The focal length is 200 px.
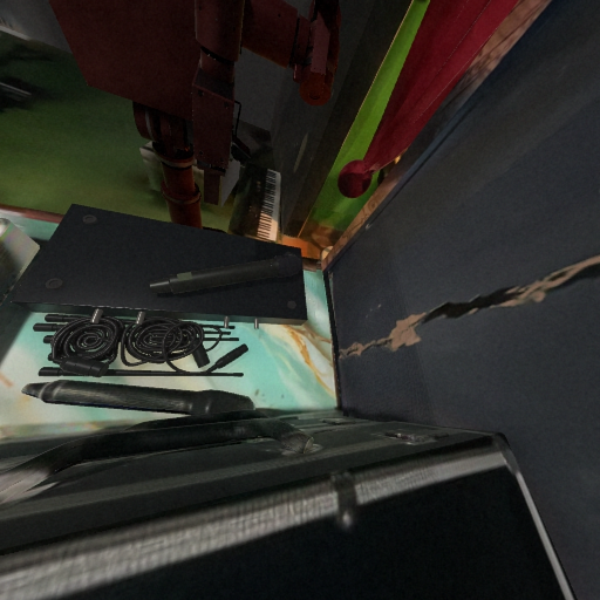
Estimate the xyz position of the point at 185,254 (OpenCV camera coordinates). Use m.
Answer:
(-0.254, -0.100, 0.435)

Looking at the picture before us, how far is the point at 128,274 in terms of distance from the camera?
0.376 m

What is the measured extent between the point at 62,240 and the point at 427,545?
2.085ft

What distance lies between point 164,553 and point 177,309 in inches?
13.84

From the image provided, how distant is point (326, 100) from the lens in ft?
1.746

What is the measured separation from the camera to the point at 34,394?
0.942ft

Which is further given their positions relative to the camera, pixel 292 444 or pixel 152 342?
pixel 152 342

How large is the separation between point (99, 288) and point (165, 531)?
1.349ft

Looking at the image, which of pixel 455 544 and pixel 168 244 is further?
pixel 168 244

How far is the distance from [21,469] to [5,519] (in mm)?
40

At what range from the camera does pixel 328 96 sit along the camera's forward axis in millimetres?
520

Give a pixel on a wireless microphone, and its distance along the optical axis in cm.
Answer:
(178, 284), 36.9 cm

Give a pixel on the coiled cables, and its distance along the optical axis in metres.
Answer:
(190, 327), 0.395 metres

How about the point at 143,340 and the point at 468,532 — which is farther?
the point at 143,340

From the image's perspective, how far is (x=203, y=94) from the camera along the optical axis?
0.692ft

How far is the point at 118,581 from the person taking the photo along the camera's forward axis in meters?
0.084

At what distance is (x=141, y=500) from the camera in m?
0.112

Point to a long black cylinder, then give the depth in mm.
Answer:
[158,400], 321 mm

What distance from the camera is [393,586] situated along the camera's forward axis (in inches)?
4.56

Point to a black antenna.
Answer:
(150, 374)

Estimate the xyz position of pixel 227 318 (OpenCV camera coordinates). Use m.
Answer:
(-0.154, 0.039, 0.416)
